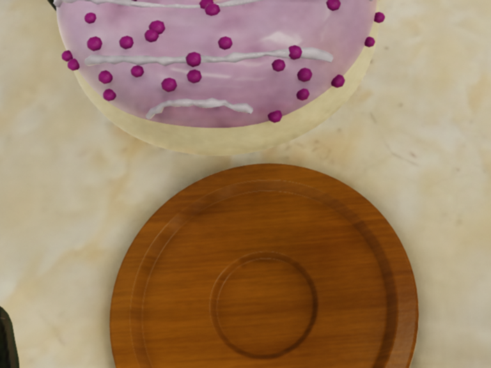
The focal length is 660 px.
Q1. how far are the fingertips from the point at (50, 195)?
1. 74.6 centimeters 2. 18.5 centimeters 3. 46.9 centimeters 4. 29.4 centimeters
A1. 2

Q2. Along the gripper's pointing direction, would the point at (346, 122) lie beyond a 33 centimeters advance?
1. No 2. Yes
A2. 1

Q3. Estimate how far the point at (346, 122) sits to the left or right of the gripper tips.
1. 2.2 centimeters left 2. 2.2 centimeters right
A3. 2

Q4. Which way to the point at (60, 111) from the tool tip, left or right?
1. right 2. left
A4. 2

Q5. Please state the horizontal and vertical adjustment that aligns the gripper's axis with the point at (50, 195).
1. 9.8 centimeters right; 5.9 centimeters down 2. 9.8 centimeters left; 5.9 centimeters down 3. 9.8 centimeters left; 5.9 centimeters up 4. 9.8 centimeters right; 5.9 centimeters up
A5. 2

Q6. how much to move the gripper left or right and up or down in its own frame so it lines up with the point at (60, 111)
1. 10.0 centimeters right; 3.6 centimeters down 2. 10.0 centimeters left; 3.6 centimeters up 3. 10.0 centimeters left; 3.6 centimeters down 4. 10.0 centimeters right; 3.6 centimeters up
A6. 3

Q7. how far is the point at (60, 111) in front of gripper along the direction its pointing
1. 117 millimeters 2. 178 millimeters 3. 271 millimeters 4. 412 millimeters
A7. 2

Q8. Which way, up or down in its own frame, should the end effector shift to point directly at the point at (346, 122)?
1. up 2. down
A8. 2

